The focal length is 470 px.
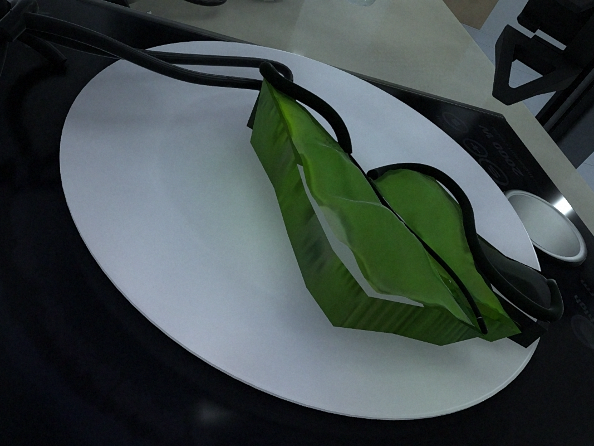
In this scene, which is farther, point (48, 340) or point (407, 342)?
point (407, 342)

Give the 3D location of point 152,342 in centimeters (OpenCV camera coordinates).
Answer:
(-5.3, 4.4, 17.4)

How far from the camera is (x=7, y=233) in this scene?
0.602ft

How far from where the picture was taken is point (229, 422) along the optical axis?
16.4 centimetres

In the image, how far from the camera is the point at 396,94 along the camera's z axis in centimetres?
40.3

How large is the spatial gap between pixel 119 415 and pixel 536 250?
0.270 m

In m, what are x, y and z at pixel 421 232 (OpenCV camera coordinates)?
(0.067, 0.005, 0.251)

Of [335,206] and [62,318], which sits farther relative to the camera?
[335,206]

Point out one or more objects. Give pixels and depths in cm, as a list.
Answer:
- black cord [58, 33]: 20.6 cm

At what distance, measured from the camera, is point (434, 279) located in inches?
8.85

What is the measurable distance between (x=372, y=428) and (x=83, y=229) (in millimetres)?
136

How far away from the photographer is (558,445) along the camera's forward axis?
0.207 metres

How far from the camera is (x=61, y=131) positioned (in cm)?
23.1

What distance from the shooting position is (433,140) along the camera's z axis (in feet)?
1.152

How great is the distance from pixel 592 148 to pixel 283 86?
3.172ft

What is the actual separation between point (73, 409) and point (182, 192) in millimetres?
108

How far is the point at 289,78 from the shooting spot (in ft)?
1.074

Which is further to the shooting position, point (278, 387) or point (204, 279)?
point (204, 279)
